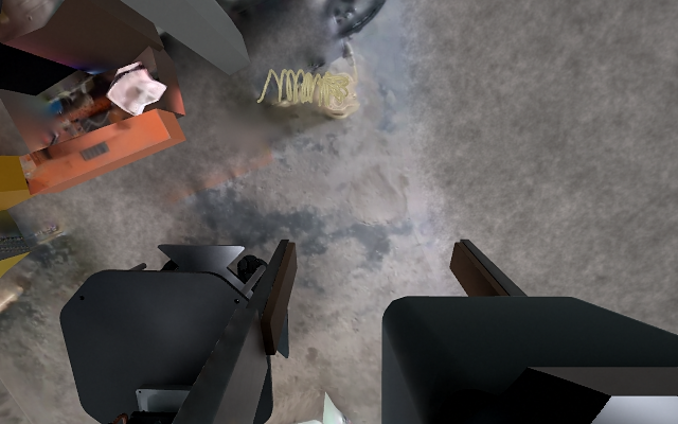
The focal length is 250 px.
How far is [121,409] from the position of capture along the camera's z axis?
66.6 cm

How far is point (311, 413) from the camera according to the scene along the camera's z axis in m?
0.92

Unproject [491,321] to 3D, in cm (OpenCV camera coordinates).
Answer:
(1.3, 1.0, 2.2)

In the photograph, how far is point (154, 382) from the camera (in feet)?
2.12

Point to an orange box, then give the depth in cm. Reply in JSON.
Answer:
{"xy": [55, 171], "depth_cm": 55.1}

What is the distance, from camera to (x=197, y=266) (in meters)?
0.78

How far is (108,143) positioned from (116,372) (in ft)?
1.91

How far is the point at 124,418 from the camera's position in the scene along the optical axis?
1.990 ft

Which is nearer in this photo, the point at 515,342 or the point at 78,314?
the point at 515,342

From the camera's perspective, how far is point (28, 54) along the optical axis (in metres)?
0.45

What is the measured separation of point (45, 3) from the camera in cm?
37.3

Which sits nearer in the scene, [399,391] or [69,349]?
[399,391]

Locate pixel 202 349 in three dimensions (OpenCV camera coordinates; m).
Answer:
(-0.342, 0.344, 0.620)

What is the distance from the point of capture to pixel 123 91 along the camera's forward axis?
53.1 centimetres

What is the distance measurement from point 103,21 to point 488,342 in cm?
67.6

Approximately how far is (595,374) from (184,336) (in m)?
0.78

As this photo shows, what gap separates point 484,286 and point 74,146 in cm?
79.3

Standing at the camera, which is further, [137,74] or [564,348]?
[137,74]

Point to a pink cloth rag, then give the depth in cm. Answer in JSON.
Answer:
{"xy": [135, 86], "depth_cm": 52.7}
